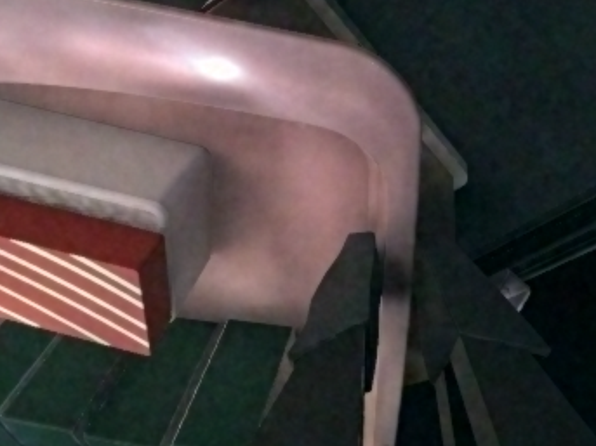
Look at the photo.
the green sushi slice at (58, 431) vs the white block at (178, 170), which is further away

That's the green sushi slice.

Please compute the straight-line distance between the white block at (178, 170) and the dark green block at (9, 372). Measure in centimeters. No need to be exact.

approx 9 centimetres

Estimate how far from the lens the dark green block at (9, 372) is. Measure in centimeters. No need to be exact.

Looks like 14 centimetres.

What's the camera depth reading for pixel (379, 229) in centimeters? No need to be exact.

Roughly 10 centimetres from the viewpoint.

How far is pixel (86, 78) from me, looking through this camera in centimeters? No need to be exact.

Estimated at 9 centimetres.

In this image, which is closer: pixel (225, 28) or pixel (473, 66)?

Pixel (225, 28).

